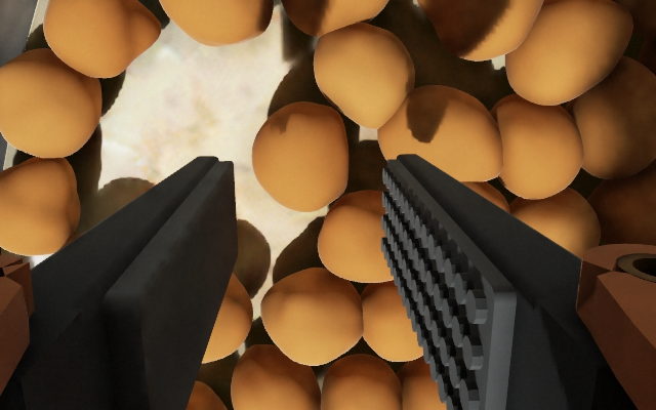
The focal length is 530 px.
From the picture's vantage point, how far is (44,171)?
140 mm

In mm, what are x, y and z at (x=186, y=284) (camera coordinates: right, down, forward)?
(-17, 9, 63)

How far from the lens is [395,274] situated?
0.092m

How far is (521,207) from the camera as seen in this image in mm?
150

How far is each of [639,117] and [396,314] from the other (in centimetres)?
8.2

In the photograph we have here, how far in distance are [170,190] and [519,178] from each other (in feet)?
0.326

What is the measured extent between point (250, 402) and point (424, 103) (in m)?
0.100

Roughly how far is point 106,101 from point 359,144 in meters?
0.076

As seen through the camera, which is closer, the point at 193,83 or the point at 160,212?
the point at 160,212

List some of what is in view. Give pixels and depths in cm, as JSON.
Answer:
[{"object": "orange ball", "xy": [282, 165], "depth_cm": 13.4}]

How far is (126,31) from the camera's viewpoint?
0.433 feet

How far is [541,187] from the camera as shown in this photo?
0.143m

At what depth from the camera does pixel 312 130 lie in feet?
0.439

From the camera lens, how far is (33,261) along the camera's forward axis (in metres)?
0.167

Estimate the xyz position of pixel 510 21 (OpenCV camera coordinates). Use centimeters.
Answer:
(4.4, -4.4, 12.6)

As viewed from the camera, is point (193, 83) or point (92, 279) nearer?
point (92, 279)

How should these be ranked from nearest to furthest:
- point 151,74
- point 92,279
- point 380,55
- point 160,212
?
1. point 92,279
2. point 160,212
3. point 380,55
4. point 151,74

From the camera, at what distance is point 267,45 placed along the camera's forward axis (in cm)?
15.2
